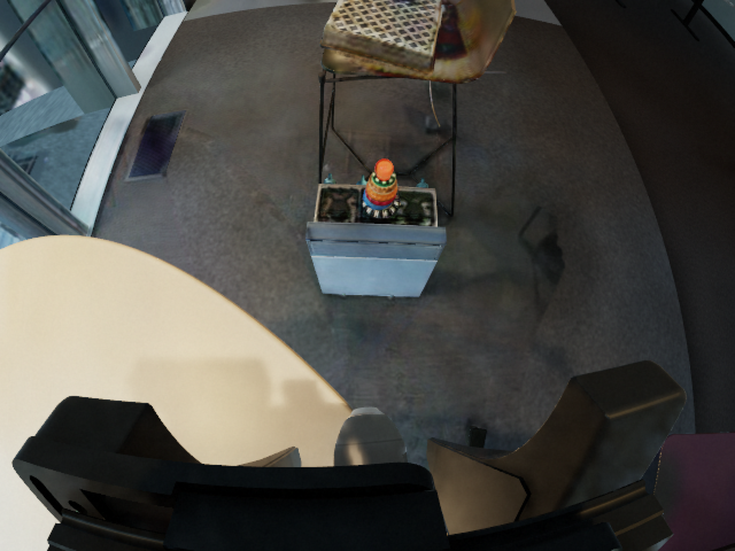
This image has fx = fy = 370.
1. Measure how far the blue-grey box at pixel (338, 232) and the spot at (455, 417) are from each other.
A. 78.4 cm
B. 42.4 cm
A
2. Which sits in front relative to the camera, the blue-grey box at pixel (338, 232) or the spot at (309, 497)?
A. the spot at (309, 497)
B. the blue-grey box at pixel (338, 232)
A
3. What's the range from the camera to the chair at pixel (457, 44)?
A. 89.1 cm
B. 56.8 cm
A
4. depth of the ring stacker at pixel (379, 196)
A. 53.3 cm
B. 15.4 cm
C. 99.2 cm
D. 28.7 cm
C
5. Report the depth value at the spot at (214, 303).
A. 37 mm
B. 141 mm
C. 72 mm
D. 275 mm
D
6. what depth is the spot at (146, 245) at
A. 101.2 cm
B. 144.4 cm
B
